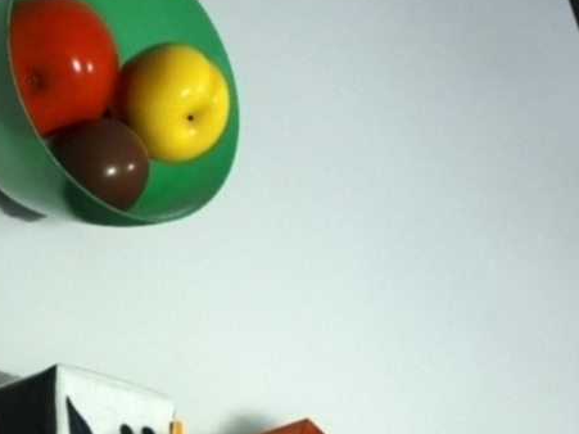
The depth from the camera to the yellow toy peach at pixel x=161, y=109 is 1.35m.
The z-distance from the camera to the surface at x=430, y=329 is 1.59m.
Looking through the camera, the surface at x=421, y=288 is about 1.59m away.
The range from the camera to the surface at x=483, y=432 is 1.59m.
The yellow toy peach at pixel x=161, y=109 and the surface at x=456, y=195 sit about 0.33m from each other.
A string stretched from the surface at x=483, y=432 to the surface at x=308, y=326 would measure 0.15m.
